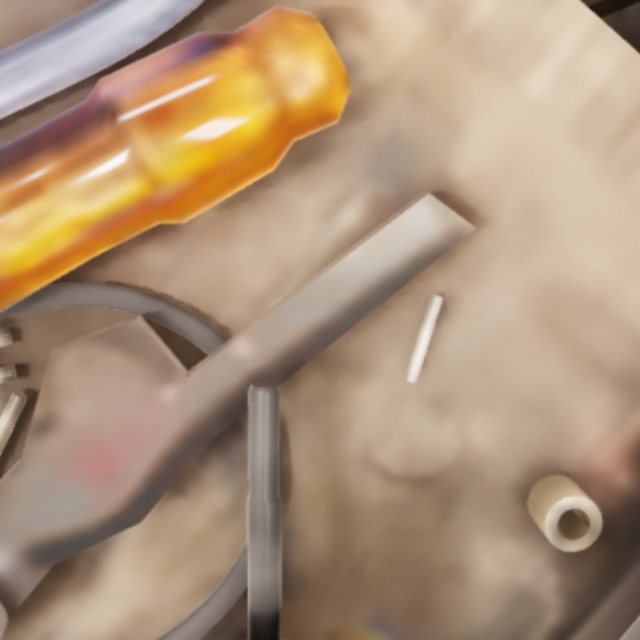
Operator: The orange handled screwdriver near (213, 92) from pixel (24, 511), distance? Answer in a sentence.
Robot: The estimated distance from pixel (24, 511) to the orange handled screwdriver near (213, 92) is 9.1 centimeters.
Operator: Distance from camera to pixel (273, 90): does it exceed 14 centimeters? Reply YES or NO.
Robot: YES.
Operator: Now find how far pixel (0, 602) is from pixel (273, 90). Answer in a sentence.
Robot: Measured in 3D, the distance from pixel (273, 90) to pixel (0, 602) is 11.4 centimeters.
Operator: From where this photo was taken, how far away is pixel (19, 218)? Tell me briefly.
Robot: The camera's distance to pixel (19, 218) comes out to 18.8 centimeters.
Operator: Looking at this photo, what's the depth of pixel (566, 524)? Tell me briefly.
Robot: Pixel (566, 524) lies at roughly 22.5 centimeters from the camera.
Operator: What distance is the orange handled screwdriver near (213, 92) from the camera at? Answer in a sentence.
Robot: Relative to the camera, the orange handled screwdriver near (213, 92) sits at a depth of 18.5 centimeters.
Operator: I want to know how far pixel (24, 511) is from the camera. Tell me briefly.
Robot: In camera coordinates, pixel (24, 511) has a depth of 20.9 centimeters.
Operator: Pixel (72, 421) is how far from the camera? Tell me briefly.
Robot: The distance between the lens and pixel (72, 421) is 20.9 centimeters.
